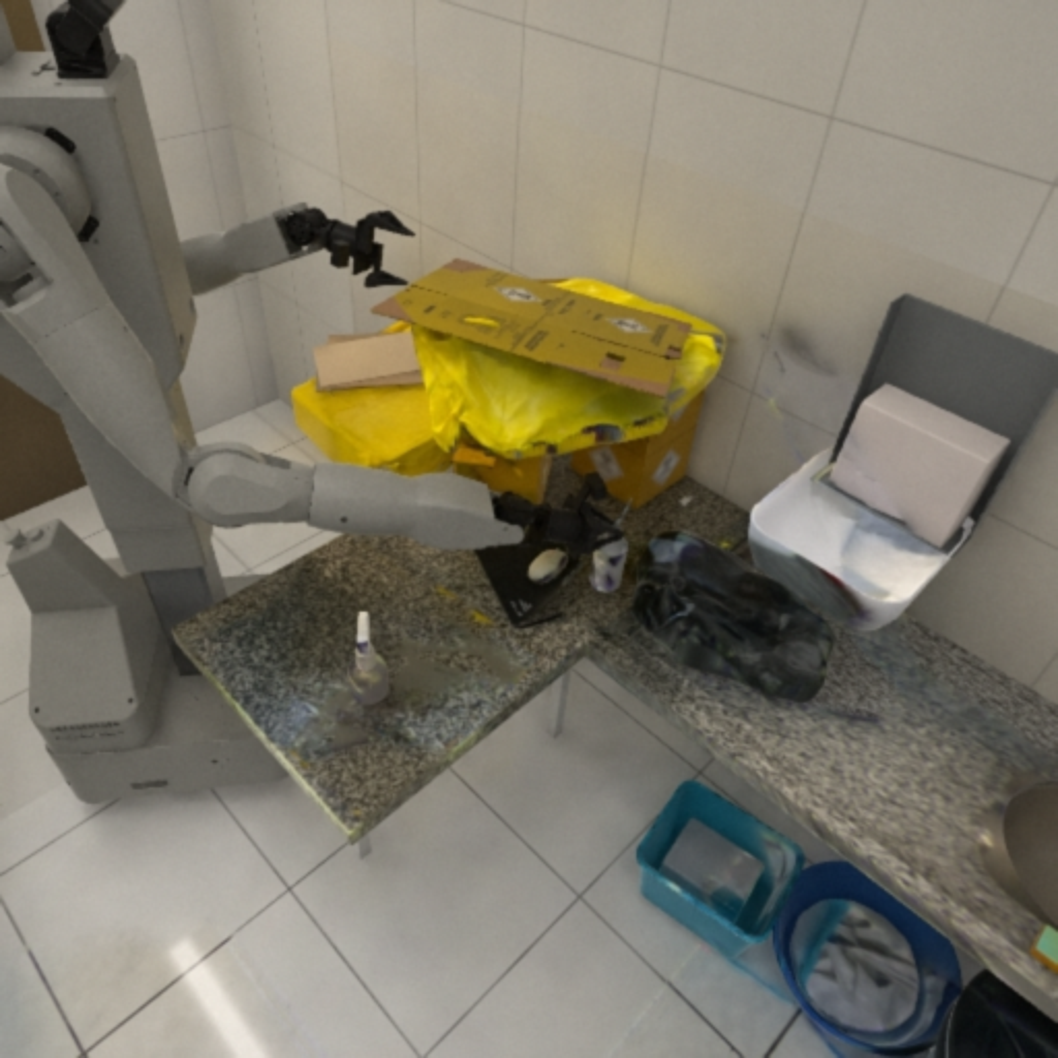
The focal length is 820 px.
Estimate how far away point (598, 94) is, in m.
1.519
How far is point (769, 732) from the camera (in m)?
1.347
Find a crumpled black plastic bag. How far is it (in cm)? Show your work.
Pixel: (728, 598)
Edge pixels: (636, 573), (826, 668)
Apparent span = √((826 - 636)² + (668 - 573)²) = 212 px
Actual span ≈ 35.8 cm
Distance from the camera = focal length · actual span / apparent span = 820 · 35.8 / 212 = 138.5 cm
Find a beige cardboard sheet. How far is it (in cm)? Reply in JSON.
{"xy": [335, 370], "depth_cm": 188.1}
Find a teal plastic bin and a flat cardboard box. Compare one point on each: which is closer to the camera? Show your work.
Teal plastic bin: pixel (780, 862), depth ≈ 181.0 cm
Flat cardboard box: pixel (505, 296), depth ≈ 147.0 cm
Comparison: 147.0 < 181.0
Closer: flat cardboard box
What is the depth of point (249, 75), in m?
2.309
